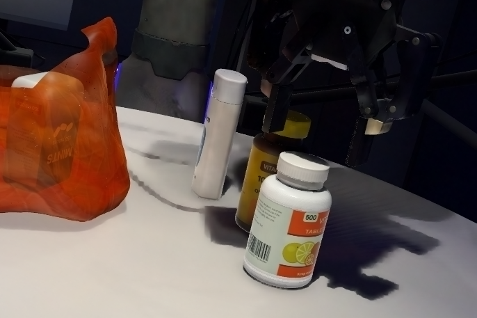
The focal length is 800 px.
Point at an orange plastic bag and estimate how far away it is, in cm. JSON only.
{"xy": [1, 165], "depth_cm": 58.6}
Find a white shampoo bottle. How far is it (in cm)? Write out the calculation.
Pixel: (213, 182)
Opposite edges: (204, 198), (225, 102)
Span in pixels = sqrt((225 - 204)^2 + (198 - 102)^2) = 98 px
Real span ≈ 9.5 cm
Depth = focal length * real span / span in pixels = 800 * 9.5 / 98 = 77.6 cm
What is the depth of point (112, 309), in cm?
53.4
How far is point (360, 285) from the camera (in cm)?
65.1
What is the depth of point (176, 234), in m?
0.672
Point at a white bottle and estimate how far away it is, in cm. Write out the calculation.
Pixel: (277, 235)
Opposite edges: (273, 285), (298, 187)
Span in pixels = sqrt((298 - 273)^2 + (285 - 187)^2) = 101 px
Real span ≈ 7.8 cm
Depth = focal length * real span / span in pixels = 800 * 7.8 / 101 = 61.8 cm
